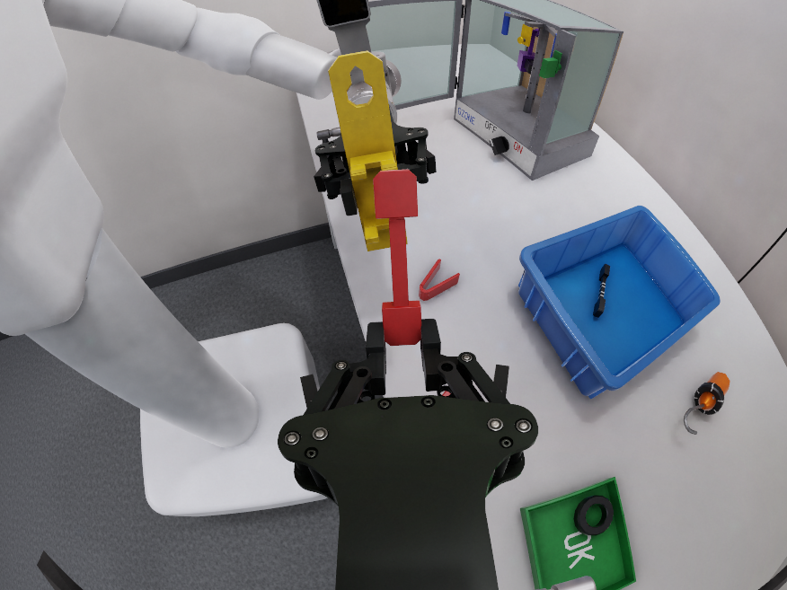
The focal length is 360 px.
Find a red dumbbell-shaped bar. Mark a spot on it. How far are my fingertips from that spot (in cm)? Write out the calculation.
Where the fingertips would meet: pixel (402, 336), depth ≈ 17.5 cm
Red dumbbell-shaped bar: pixel (386, 189), depth ≈ 14.6 cm
Ahead = object depth - fingertip depth = 14.6 - 17.5 = -2.9 cm
Right of the fingertips ≈ -0.7 cm
Down from the fingertips ≈ -6.6 cm
Straight-line distance = sqrt(ahead^2 + right^2 + down^2) = sqrt((-2.9)^2 + (-0.7)^2 + (-6.6)^2) = 7.2 cm
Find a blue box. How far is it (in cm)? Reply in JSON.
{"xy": [603, 354], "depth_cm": 37.1}
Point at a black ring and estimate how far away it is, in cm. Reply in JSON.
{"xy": [585, 503], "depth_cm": 26.6}
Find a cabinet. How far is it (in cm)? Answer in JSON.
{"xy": [526, 134], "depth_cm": 54.5}
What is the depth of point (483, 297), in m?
0.422
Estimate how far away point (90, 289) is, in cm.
29.0
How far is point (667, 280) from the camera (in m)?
0.407
